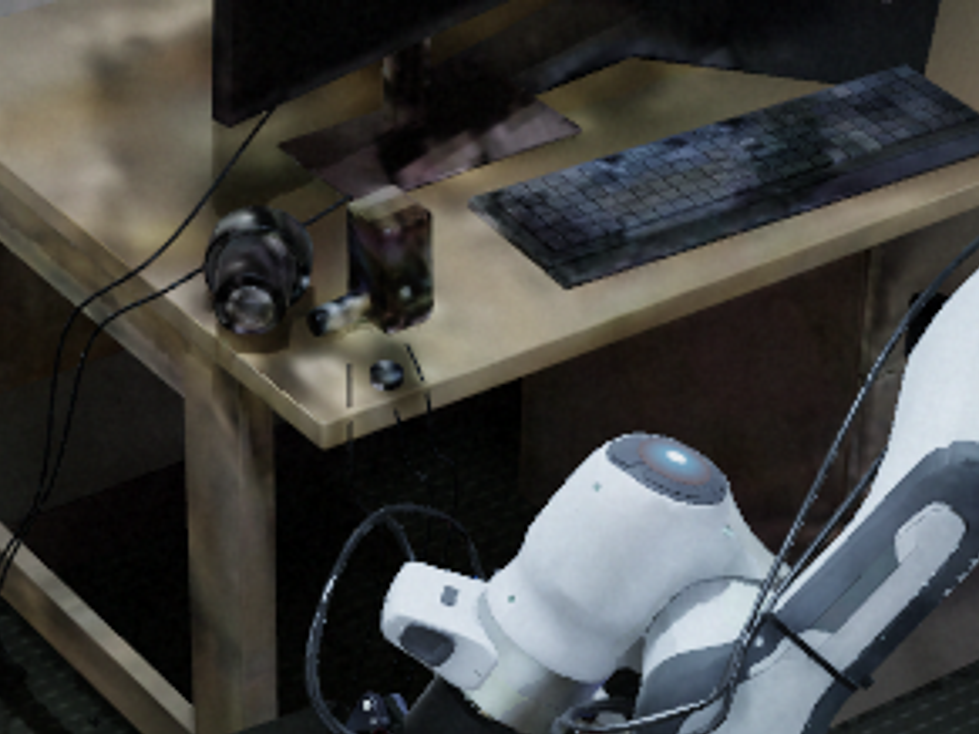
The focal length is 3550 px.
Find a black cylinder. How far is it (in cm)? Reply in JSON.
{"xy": [264, 287], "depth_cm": 303.2}
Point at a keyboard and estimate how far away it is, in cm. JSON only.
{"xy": [721, 159], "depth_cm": 332.1}
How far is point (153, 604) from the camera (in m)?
4.08
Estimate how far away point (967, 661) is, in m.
3.98
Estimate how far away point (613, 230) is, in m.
3.21
